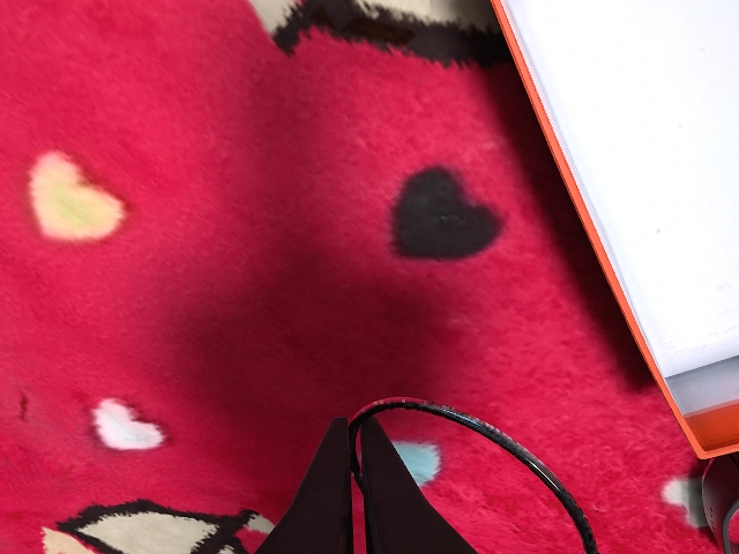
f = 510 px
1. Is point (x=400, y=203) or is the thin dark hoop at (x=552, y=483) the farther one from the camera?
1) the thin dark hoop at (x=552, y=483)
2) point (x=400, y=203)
2
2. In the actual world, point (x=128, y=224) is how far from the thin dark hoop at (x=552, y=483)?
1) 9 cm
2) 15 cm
2
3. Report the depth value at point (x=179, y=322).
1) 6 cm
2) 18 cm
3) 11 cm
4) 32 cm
2
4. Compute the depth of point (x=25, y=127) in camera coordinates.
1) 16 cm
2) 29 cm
1
